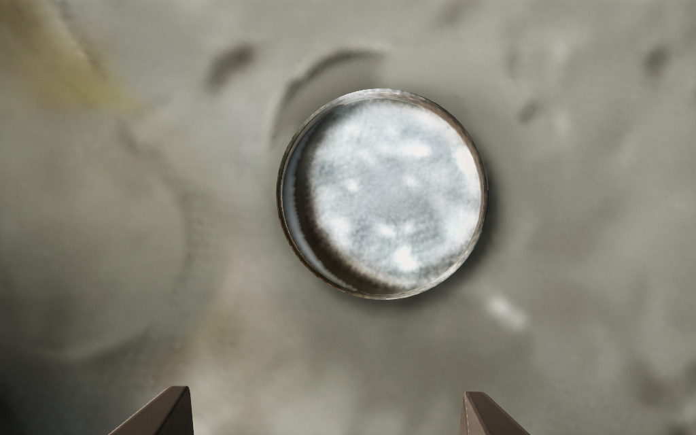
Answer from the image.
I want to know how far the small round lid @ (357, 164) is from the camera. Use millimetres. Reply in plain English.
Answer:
Looking through the camera, the small round lid @ (357, 164) is about 342 mm away.
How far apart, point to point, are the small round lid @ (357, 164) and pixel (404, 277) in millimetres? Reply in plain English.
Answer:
The small round lid @ (357, 164) and pixel (404, 277) are 55 mm apart.
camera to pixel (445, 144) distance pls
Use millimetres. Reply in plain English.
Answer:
The scene depth at pixel (445, 144) is 344 mm.
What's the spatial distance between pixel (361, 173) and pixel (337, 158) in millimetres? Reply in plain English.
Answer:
The distance from pixel (361, 173) to pixel (337, 158) is 13 mm.
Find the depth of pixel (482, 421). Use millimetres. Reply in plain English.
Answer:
From the viewpoint of this photo, pixel (482, 421) is 98 mm away.
